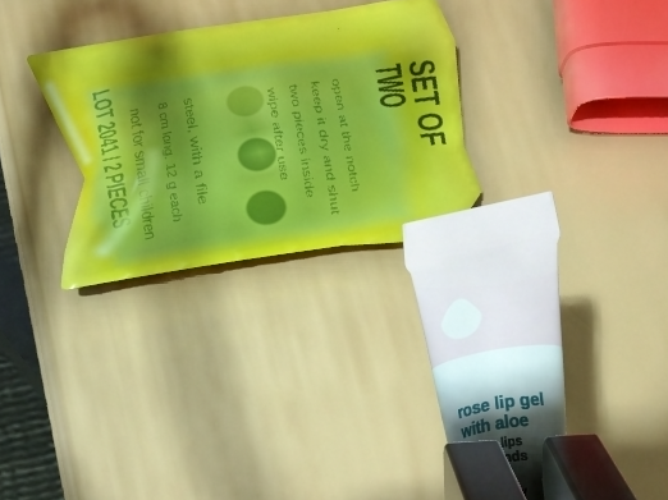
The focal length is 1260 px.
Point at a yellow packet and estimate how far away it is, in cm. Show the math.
Location: (193, 133)
Edges: (79, 167), (460, 110)
Size in the image = √((460 − 79)² + (167 − 110)²) = 385 px
True size ≈ 9.1 cm
Distance from the camera = focal length × true size ÷ size in the image = 1260 × 9.1 ÷ 385 = 29.8 cm
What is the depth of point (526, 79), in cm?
31.1
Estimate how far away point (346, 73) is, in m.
0.299
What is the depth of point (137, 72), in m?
0.296
